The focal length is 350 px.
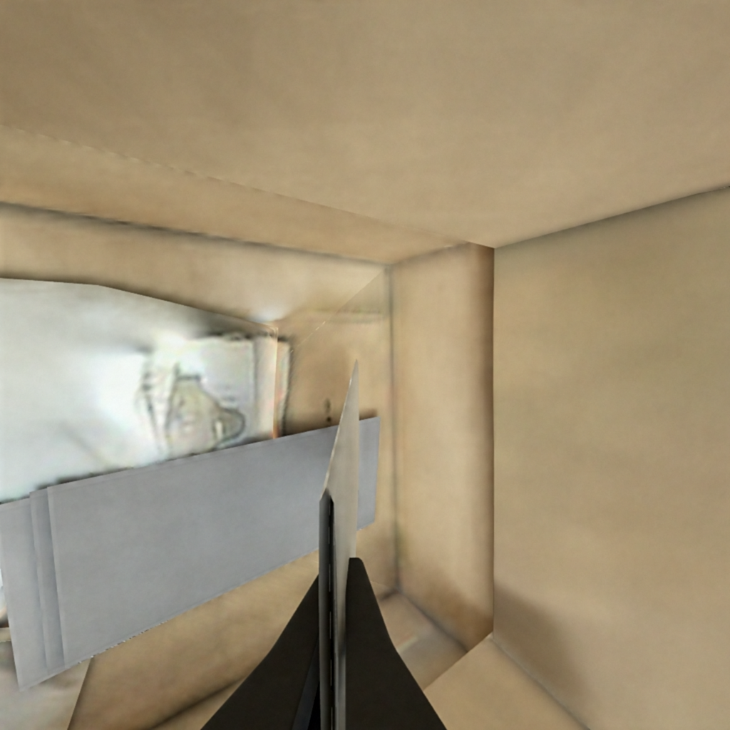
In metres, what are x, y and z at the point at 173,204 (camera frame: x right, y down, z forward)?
(-0.086, -0.072, 0.155)

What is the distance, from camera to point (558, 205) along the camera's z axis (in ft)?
0.442

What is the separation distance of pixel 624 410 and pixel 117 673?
29.9 cm

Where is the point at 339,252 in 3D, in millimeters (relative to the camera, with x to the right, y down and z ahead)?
(-18, -79, 244)

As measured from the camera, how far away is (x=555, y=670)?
19.2 centimetres

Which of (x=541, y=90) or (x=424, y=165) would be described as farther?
(x=424, y=165)

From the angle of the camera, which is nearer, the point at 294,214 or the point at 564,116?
the point at 564,116

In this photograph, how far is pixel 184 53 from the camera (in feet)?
0.203

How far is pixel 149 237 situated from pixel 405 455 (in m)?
0.234

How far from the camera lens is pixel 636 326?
14.6 cm

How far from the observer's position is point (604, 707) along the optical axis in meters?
0.175

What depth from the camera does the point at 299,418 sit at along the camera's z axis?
0.247 meters

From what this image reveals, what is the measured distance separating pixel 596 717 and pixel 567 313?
0.683ft

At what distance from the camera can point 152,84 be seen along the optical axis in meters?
0.068

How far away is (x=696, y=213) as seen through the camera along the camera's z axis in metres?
0.129

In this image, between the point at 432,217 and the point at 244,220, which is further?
the point at 244,220

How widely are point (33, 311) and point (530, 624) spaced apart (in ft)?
0.986

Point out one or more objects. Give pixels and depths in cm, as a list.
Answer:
- grey flat panel (51, 615): 15.9 cm
